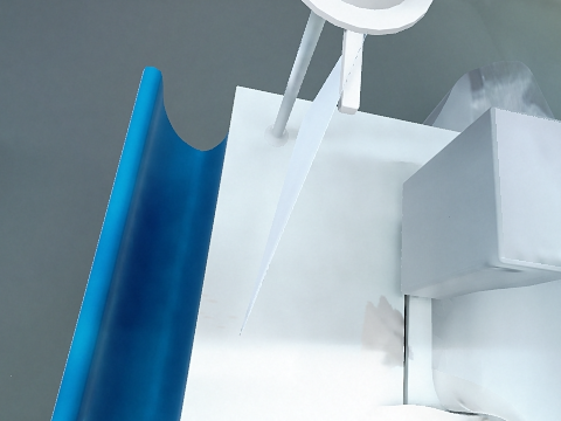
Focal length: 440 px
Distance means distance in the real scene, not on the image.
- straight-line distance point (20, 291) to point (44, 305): 0.073 m.
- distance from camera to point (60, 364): 1.119 m.
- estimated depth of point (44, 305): 1.156 m.
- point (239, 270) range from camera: 0.498 m.
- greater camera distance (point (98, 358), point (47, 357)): Point (47, 357).
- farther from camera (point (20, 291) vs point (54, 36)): Point (54, 36).
